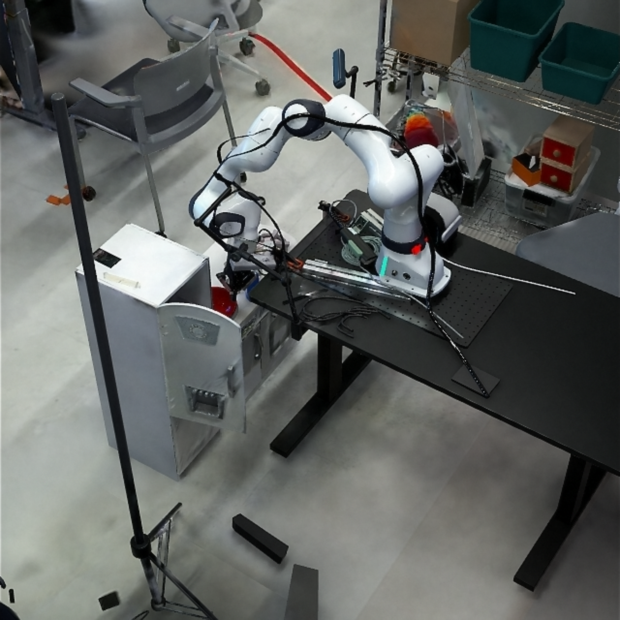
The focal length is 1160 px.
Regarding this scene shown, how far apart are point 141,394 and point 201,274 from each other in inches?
17.37

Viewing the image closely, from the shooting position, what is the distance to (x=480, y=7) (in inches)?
163.75

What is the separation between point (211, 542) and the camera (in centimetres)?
367.4

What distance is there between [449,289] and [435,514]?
31.42 inches

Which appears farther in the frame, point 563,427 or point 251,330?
point 251,330

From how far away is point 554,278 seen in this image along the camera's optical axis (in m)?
3.462

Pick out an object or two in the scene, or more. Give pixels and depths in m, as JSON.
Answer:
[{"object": "toy fridge door", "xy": [197, 365], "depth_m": 3.379}]

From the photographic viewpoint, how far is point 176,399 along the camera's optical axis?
3.522 m

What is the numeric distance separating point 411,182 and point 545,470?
127.0 cm

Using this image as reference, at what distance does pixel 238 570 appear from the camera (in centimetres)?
360.1

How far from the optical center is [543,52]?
4.075 m

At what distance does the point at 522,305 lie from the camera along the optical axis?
338.0 centimetres

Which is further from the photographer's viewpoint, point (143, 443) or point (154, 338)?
point (143, 443)

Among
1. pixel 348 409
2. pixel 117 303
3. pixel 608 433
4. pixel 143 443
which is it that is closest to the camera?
pixel 608 433

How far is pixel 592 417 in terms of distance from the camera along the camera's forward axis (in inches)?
121.32

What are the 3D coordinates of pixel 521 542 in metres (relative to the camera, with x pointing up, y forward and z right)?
(-0.738, 3.676, 0.670)

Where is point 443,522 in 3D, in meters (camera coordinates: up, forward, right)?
(-0.683, 3.731, 0.428)

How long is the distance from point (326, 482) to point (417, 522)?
1.077ft
